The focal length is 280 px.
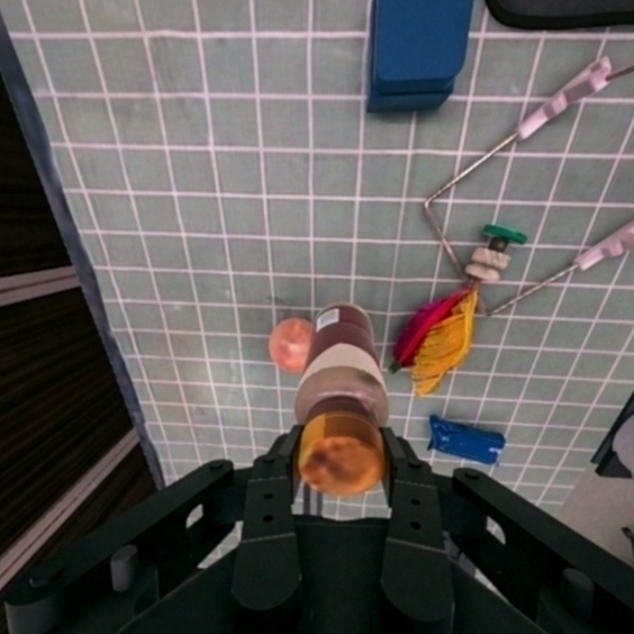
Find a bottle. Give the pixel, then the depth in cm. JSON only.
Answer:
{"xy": [347, 374], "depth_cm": 14.0}

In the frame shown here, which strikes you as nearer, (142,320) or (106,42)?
(106,42)

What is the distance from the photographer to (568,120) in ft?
0.866

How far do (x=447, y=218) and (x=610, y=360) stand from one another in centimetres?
27.6

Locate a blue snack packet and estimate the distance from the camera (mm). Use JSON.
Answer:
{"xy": [485, 452], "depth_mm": 341}

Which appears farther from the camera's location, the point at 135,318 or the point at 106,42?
the point at 135,318

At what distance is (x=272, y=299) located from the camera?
0.339 metres

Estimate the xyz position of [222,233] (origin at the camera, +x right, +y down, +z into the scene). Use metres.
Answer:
(-0.102, -0.084, 0.321)

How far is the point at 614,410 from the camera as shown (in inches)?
13.43

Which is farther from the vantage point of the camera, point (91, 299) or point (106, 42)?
point (91, 299)

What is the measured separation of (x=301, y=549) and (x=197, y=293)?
32.9 cm

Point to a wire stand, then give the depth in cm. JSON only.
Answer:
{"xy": [581, 89], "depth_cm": 22.6}

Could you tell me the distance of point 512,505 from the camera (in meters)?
0.070

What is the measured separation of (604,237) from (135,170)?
1.580 feet

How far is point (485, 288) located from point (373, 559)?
0.323 meters

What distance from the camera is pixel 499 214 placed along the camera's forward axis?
0.289 metres

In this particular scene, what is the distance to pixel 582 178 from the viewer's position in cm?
27.4

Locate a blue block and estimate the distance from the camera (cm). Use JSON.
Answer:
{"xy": [429, 7], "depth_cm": 20.7}

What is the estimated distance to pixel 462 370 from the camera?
343 millimetres

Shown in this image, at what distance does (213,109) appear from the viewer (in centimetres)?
28.8

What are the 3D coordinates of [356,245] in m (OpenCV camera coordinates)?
(0.045, -0.070, 0.312)
